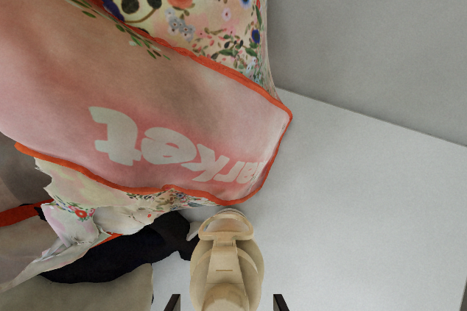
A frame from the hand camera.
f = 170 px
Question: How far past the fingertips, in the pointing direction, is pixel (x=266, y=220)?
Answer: 24.3 cm forward.

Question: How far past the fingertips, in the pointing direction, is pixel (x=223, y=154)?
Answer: 3.7 cm forward.

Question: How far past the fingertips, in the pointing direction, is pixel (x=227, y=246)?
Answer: 1.5 cm forward.

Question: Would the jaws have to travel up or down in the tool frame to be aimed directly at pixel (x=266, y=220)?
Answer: In the end effector's frame, the vertical direction toward pixel (x=266, y=220) is up.

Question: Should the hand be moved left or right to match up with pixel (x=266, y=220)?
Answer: Easy: right.

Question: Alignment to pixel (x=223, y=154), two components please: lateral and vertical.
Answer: Roughly 0.5 cm to the left and 13.5 cm up.

